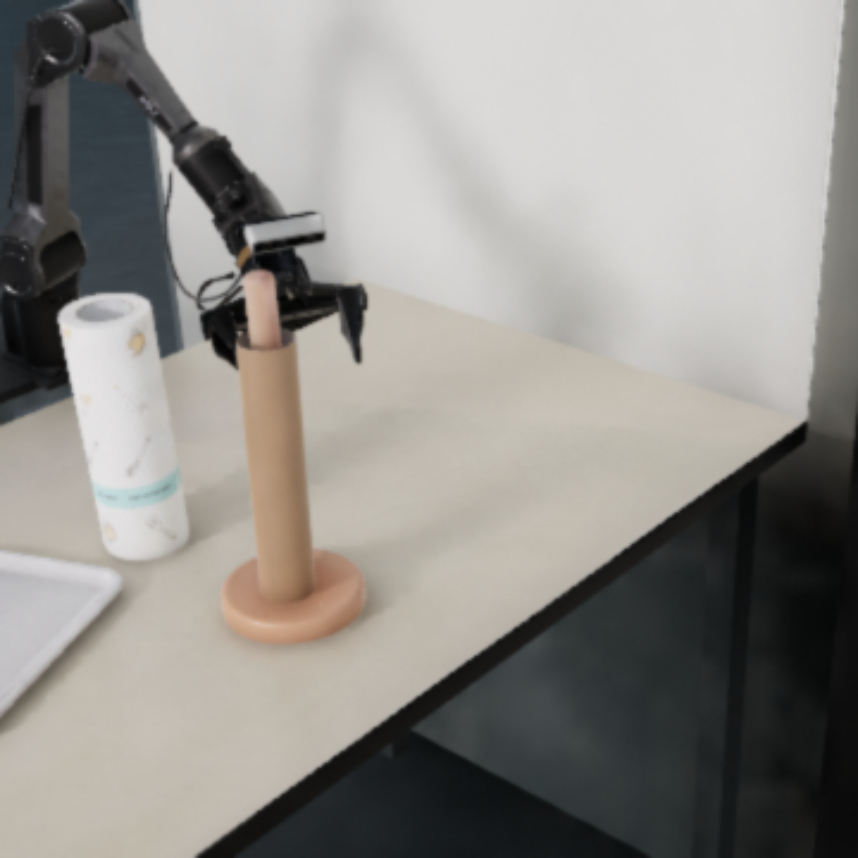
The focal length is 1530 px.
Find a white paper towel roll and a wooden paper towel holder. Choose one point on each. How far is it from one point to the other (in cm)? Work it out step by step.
White paper towel roll: at (122, 454), depth ≈ 140.3 cm
Wooden paper towel holder: at (270, 625), depth ≈ 133.2 cm
Offset across the image ≈ 21.0 cm
Depth offset = 140.3 - 133.2 = 7.1 cm
Total distance = sqrt(offset across the image^2 + depth offset^2) = sqrt(21.0^2 + 7.1^2) = 22.2 cm
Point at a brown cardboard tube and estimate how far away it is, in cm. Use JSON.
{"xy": [277, 394], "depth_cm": 126.5}
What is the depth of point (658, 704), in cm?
203.8
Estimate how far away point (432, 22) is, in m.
1.839
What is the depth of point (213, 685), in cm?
128.9
